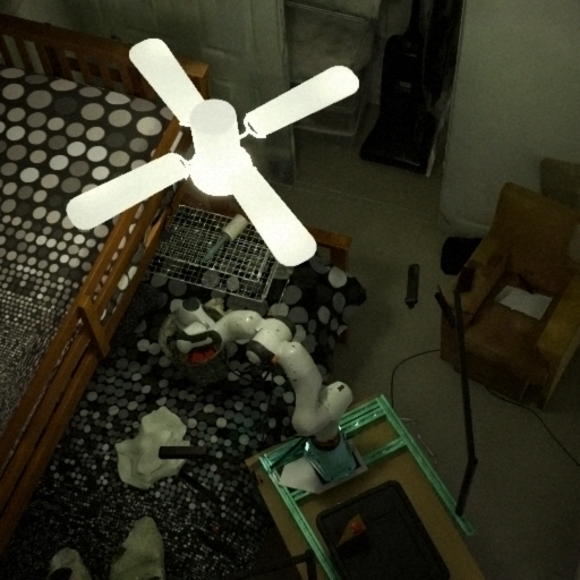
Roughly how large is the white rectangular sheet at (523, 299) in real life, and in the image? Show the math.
Real size ≈ 21.8 cm
Edges: (501, 290), (545, 309)
Size in pixels = √((545 - 501)² + (309 - 290)²) = 48 px
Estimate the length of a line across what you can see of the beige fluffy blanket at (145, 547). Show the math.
Real size ≈ 17.0 cm
Edges: (117, 547), (162, 547)
Size in pixels = 162 - 117 = 45 px
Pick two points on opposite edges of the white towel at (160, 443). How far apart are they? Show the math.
Real size ≈ 32.8 cm
Edges: (122, 481), (182, 423)
Size in pixels = √((182 - 122)² + (481 - 423)²) = 83 px
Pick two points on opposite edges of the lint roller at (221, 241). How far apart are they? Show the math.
Real size ≈ 23.4 cm
Edges: (206, 259), (243, 217)
Size in pixels = √((243 - 206)² + (259 - 217)²) = 56 px
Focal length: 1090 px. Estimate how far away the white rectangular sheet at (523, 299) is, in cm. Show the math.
Depth = focal length × real size / size in pixels = 1090 × 21.8 / 48 = 495.0 cm
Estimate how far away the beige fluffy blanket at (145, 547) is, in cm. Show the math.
Depth = focal length × real size / size in pixels = 1090 × 17.0 / 45 = 411.8 cm
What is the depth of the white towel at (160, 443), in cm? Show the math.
Depth = focal length × real size / size in pixels = 1090 × 32.8 / 83 = 430.7 cm
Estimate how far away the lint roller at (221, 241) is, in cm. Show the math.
Depth = focal length × real size / size in pixels = 1090 × 23.4 / 56 = 455.5 cm
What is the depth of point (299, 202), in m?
5.940
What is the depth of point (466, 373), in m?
3.876
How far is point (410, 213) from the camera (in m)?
5.868
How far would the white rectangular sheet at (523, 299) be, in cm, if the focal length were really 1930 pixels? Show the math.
Depth = focal length × real size / size in pixels = 1930 × 21.8 / 48 = 876.5 cm
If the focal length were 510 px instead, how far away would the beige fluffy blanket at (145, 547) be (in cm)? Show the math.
Depth = focal length × real size / size in pixels = 510 × 17.0 / 45 = 192.7 cm
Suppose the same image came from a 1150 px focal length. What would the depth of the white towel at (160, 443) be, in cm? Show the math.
Depth = focal length × real size / size in pixels = 1150 × 32.8 / 83 = 454.5 cm
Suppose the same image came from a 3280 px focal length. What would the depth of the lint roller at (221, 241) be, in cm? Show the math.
Depth = focal length × real size / size in pixels = 3280 × 23.4 / 56 = 1370.6 cm
